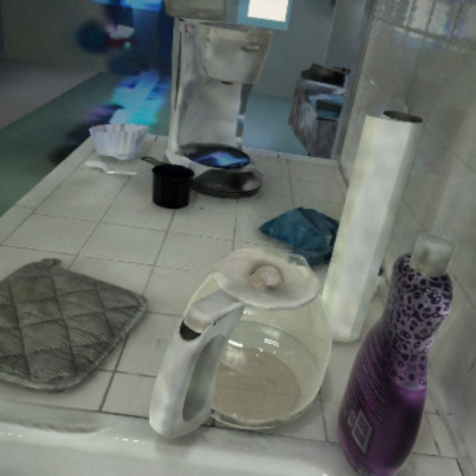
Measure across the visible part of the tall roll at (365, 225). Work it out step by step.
Actual size ≈ 5.8 cm
Endpoints: (341, 218), (390, 232)
Size in the image = sqrt((390 - 341)^2 + (232 - 218)^2) = 51 px
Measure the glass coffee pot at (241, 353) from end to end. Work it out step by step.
Actual size ≈ 17.1 cm
Endpoints: (228, 424), (272, 250)
Size in the image = sqrt((272 - 228)^2 + (424 - 250)^2) = 179 px
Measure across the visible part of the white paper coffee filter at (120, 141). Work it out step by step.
Actual size ≈ 10.6 cm
Endpoints: (94, 141), (144, 141)
Size in the image = 144 - 94 = 50 px
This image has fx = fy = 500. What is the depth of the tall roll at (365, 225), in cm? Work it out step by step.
Depth = focal length * actual size / size in the image = 500 * 5.8 / 51 = 56.9 cm
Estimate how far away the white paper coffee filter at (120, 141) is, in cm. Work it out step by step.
Depth = focal length * actual size / size in the image = 500 * 10.6 / 50 = 106.0 cm
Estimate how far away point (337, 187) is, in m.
1.125
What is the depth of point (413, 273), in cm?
37.7
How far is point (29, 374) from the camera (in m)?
0.499
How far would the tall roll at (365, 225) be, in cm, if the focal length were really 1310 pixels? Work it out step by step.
Depth = focal length * actual size / size in the image = 1310 * 5.8 / 51 = 149.0 cm
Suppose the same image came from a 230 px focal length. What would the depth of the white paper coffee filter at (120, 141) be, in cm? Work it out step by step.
Depth = focal length * actual size / size in the image = 230 * 10.6 / 50 = 48.8 cm
